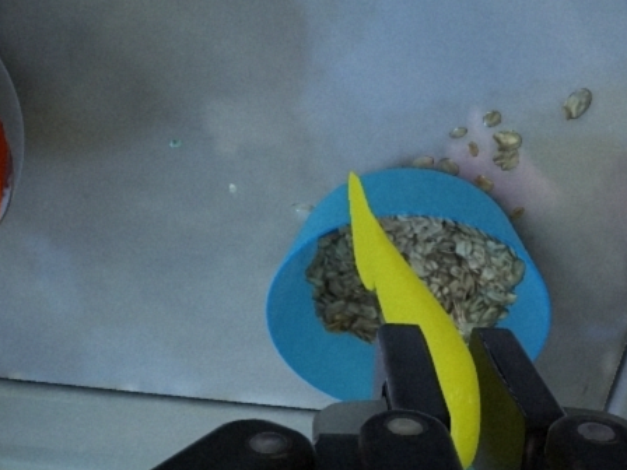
Give me the range from the camera to the spot at (252, 147). Use centimetres. No need to be exact. Use a full sentence.
The spot at (252, 147) sits 41 centimeters from the camera.
what depth is the spot at (289, 188) at
Use centimetres. No need to be exact. Use a full sentence.
The picture puts the spot at (289, 188) at a depth of 43 centimeters.
dist the spot at (289, 188) to the spot at (588, 130), in centimetres? No need to be exact. Use a full sentence.
The distance of the spot at (289, 188) from the spot at (588, 130) is about 13 centimeters.
The spot at (435, 73) — depth, in centimetres? No need to be exact. Use a full sentence.
The range from the camera to the spot at (435, 73) is 38 centimeters.
does the camera sit more than 70 centimeters from the spot at (340, 326)
Return a boolean.
false
Quick one: the spot at (521, 406) or the spot at (588, 130), which is farther out from the camera? Use a full sentence.
From the camera's viewpoint, the farther of the spot at (588, 130) and the spot at (521, 406) is the spot at (588, 130).
For this image, determine the depth of the spot at (198, 91). Use centimetres. No need to be exact. Use a full sentence.
By my estimate, the spot at (198, 91) is 40 centimeters from the camera.
